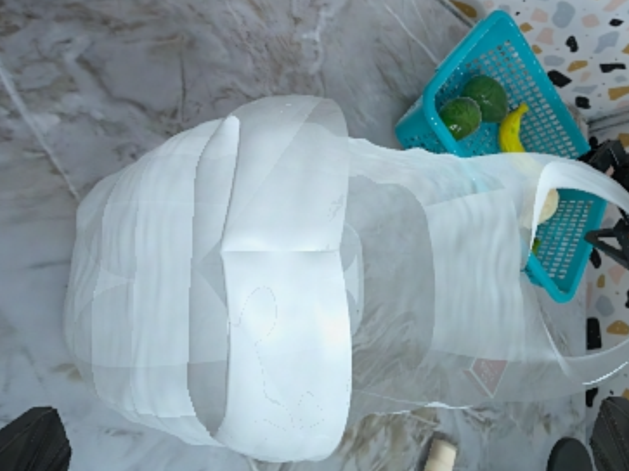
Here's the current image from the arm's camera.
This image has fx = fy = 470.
Input: In the end effector's frame, what is the left/right and up/down move toward the white plastic bag @ (307,251)?
Output: Left by 1.0 cm, then up by 0.3 cm
Input: How much more forward travel do the fingers need to be level with the white plastic bag @ (307,251)?
Output: 5.2 cm
